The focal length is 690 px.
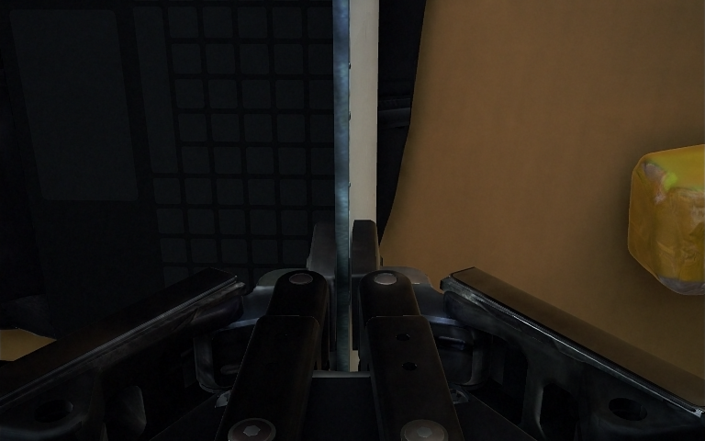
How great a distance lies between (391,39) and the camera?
0.361m

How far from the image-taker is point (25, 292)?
0.427 m

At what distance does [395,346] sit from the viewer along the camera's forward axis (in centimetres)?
12.2

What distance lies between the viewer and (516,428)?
0.112 meters

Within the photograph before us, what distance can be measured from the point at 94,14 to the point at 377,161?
0.168m

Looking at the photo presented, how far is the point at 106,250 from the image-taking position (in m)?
0.406

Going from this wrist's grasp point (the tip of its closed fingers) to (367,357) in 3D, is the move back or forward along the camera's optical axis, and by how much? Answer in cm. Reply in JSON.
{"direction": "back", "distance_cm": 7.1}

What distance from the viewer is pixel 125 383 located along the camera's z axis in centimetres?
12.9

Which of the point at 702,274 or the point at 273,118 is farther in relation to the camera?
the point at 273,118

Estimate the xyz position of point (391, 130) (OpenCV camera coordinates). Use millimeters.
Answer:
(21, -49, 377)

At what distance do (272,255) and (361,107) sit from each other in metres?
0.206

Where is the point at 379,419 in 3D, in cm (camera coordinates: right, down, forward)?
(0.4, 3.1, 10.7)

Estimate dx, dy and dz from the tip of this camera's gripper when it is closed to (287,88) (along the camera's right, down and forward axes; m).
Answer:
(-0.032, -0.079, 0.165)

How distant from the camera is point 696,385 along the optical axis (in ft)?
0.367

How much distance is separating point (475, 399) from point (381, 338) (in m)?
0.020

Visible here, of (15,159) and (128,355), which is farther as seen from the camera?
(15,159)

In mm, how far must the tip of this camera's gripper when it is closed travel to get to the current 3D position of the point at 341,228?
24

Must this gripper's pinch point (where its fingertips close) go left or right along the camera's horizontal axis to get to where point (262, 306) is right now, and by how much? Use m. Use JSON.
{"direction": "left", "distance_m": 0.018}

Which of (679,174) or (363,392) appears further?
(679,174)

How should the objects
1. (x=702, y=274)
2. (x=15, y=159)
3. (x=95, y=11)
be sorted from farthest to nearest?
1. (x=15, y=159)
2. (x=95, y=11)
3. (x=702, y=274)

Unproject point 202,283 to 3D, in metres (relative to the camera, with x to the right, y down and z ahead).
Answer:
(-0.032, 0.013, 0.146)

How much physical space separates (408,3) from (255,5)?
0.078 meters

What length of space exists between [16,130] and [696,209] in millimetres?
351

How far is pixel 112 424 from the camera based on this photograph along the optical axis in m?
0.139

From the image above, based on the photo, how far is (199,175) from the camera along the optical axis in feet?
1.266

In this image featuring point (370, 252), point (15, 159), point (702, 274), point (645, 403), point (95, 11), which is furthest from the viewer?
point (15, 159)

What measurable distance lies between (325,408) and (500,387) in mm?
54
